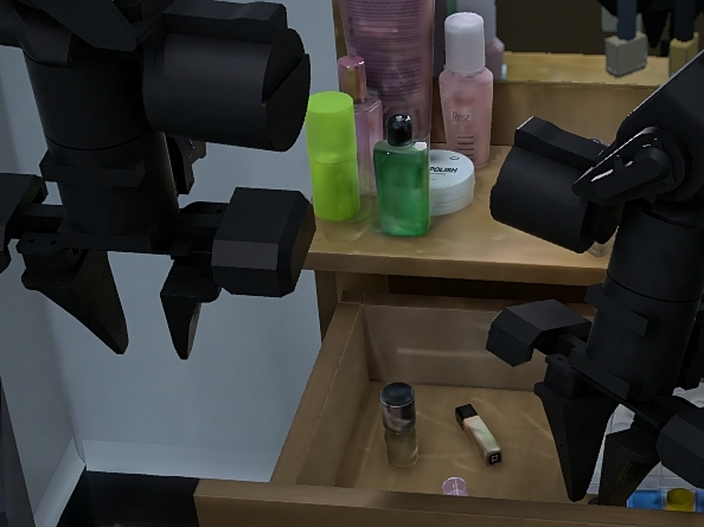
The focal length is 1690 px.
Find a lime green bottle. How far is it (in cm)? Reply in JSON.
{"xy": [338, 186], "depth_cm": 120.0}
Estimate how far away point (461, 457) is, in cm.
118.6
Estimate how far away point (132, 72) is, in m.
0.791
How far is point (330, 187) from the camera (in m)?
1.200
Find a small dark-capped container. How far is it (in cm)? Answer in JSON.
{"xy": [407, 441], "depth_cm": 116.3}
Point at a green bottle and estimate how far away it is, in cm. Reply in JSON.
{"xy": [405, 214], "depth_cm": 118.4}
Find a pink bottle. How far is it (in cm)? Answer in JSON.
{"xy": [471, 117], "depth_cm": 125.0}
